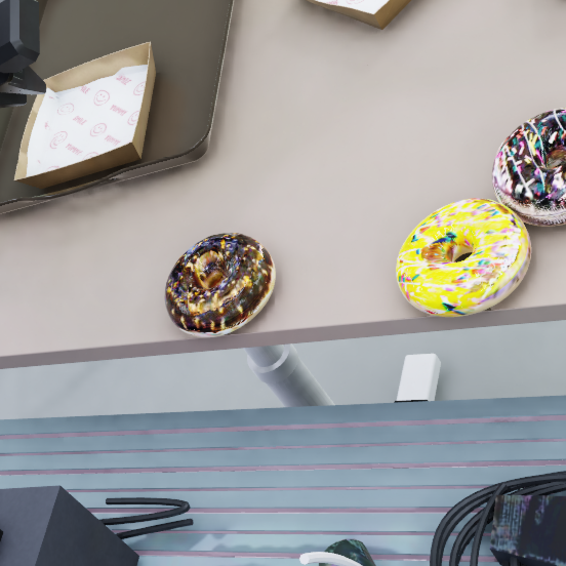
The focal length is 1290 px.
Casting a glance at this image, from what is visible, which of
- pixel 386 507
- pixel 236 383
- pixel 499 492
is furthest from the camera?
pixel 236 383

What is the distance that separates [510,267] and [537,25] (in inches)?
10.99

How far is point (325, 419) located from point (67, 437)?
27.0 cm

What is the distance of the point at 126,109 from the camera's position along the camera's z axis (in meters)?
1.256

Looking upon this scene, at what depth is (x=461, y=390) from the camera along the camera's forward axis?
6.635 feet

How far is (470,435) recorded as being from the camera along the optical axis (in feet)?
3.382

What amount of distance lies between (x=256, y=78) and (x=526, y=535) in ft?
1.672

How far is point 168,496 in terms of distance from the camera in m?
1.125

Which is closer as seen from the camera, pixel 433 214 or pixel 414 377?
pixel 433 214

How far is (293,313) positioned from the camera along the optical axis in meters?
1.004

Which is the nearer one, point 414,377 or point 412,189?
point 412,189

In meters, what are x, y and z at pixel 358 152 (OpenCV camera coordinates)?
(0.064, -0.110, 1.084)

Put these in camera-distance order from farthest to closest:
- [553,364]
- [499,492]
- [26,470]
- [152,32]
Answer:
[553,364] → [152,32] → [26,470] → [499,492]

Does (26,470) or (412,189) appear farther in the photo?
(26,470)

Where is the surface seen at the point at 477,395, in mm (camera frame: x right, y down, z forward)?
(301, 174, 2004)

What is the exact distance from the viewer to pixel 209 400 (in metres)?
2.243

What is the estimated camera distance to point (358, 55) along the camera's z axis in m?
1.163

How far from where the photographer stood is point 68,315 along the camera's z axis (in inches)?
44.14

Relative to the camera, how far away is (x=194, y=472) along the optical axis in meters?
1.130

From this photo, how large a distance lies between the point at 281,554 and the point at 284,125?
14.73 inches

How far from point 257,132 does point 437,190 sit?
0.696 ft

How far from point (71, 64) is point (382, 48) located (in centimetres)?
37.8

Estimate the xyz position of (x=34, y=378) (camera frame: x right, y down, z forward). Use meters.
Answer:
(-0.477, 0.184, 2.476)
